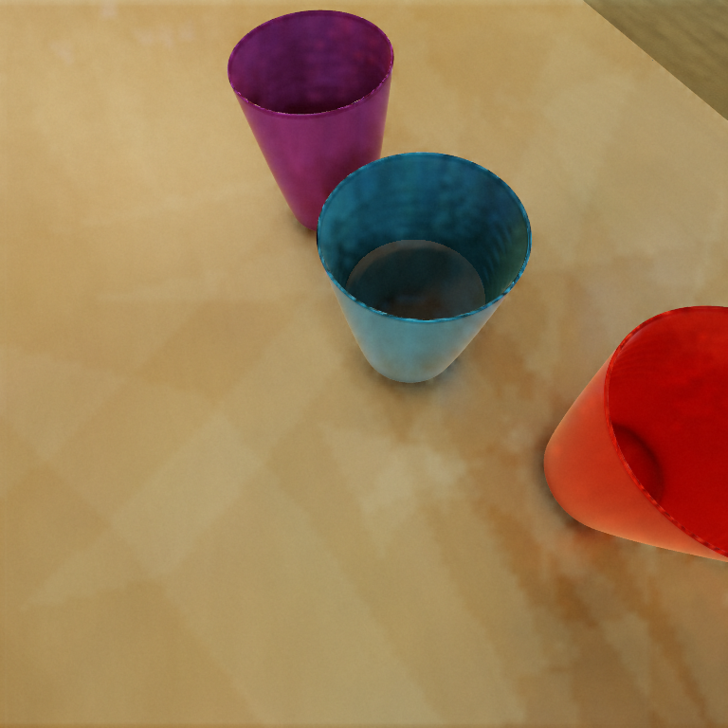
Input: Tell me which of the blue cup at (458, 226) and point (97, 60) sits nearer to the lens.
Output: The blue cup at (458, 226)
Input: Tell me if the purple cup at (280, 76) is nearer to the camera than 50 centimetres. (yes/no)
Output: Yes
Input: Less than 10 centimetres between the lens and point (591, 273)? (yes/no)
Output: No
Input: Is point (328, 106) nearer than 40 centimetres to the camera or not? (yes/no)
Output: Yes
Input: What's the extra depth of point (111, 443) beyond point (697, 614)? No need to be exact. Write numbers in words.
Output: Four centimetres
